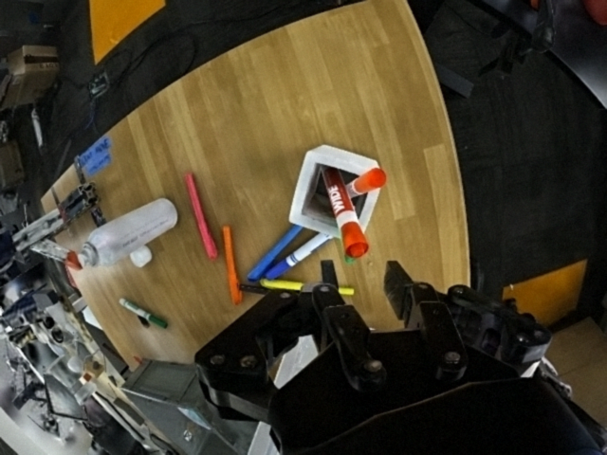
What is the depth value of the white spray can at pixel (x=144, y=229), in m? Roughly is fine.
That's 0.31 m.
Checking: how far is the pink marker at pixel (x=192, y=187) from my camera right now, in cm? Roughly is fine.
Its depth is about 35 cm.
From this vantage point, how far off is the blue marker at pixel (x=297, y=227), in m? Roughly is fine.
Somewhere near 0.34 m.
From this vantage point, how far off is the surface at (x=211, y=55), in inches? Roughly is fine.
Roughly 38 in from the viewpoint.
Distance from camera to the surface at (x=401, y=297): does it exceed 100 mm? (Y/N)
Y
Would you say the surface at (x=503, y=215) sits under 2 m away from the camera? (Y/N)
Y
